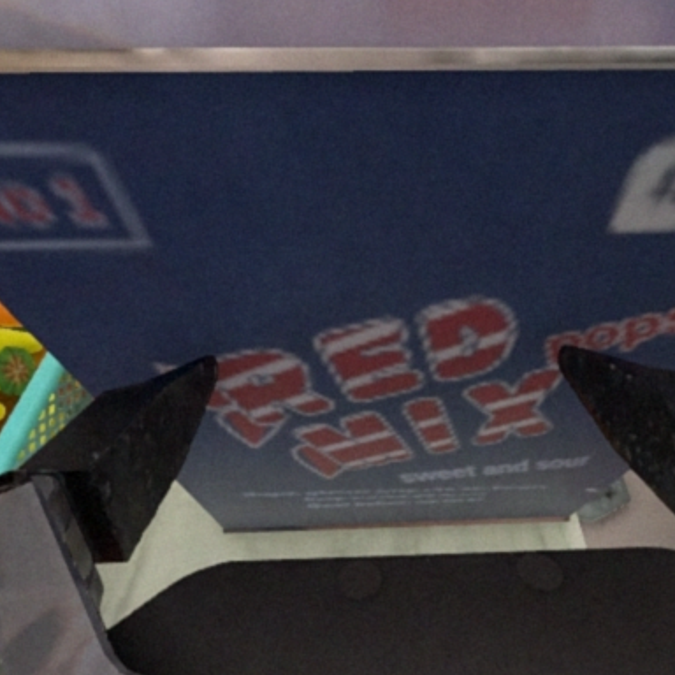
(1) Which is farther away in this picture, the green cone favor at pixel column 4, row 377 or point column 493, row 210? Return JSON.
Solution: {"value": "green cone favor at pixel column 4, row 377"}
(2) Which is farther away in this picture, point column 234, row 364 or point column 118, row 257? Return JSON.
Solution: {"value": "point column 234, row 364"}
(3) Which is farther away in this picture, point column 241, row 171 or point column 220, row 466? Return JSON.
Solution: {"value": "point column 220, row 466"}
(4) What's the range from the camera to point column 471, row 261? (Unit: metres) Return JSON.
Solution: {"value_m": 0.103}
(5) I want to know how far point column 113, row 204 is from the camera. (Unit: metres) Return JSON.
Solution: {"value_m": 0.095}
(6) Can you measure the green cone favor at pixel column 4, row 377 to point column 118, row 257? (Unit: metres) Return JSON.
Solution: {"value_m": 0.258}
(7) How far apart are point column 471, row 261 and point column 234, row 364 in real space, point to point? (Unit: metres) Return JSON.
Solution: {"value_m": 0.081}
